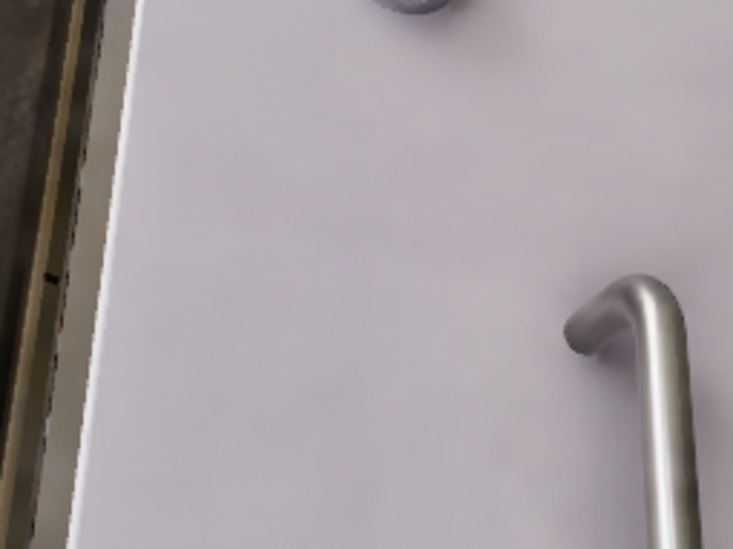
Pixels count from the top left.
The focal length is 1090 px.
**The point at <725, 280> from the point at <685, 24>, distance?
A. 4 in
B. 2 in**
B

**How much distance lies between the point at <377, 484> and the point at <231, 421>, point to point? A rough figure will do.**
1 in

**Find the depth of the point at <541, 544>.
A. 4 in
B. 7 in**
B

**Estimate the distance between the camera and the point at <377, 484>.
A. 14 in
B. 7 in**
B

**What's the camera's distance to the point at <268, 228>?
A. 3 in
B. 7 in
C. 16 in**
B

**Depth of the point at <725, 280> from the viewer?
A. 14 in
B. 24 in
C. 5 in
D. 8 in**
D

